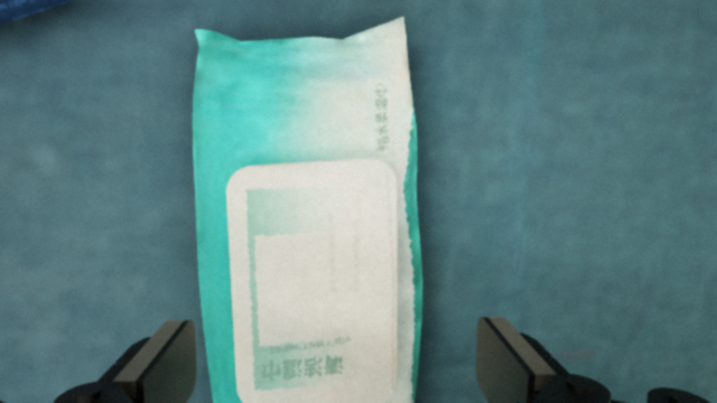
I want to know how far the spot at pixel (530, 293) is from the spot at pixel (142, 211). [inches]

8.0

If you measured straight from the spot at pixel (240, 159) to the spot at pixel (55, 116) with a ruler, what would you get in inches?

4.1

Please estimate how far the spot at pixel (478, 12) lies from the spot at pixel (538, 36). [inches]

1.2

nearer the camera? the spot at pixel (530, 293) or the spot at pixel (240, 159)

spot at pixel (240, 159)

